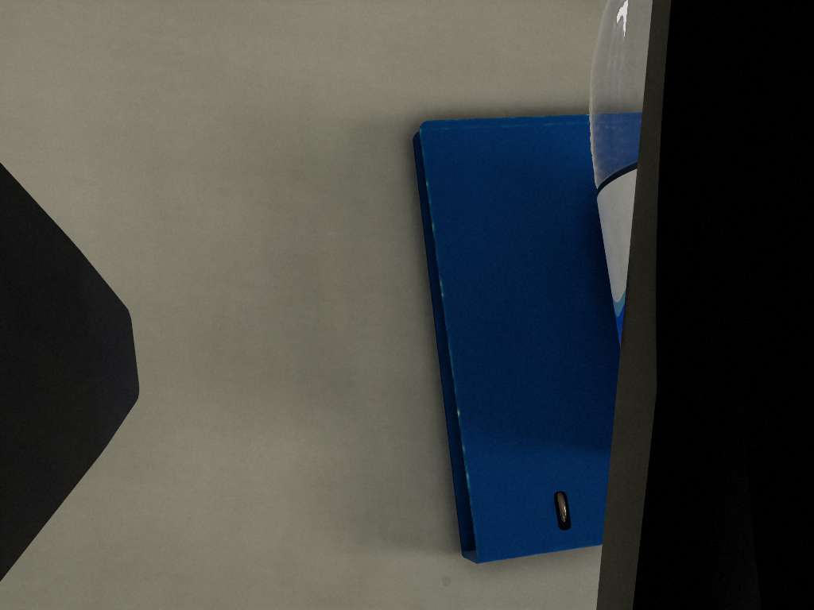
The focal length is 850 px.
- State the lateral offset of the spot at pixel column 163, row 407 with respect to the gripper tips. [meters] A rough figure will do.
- 0.08 m to the left
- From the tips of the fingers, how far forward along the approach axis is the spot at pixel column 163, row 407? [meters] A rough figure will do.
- 0.16 m
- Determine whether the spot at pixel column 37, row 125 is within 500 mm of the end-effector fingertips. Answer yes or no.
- Yes
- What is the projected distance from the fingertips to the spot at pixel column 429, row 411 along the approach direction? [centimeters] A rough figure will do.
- 17 cm
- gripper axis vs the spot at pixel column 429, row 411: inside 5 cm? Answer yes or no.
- No
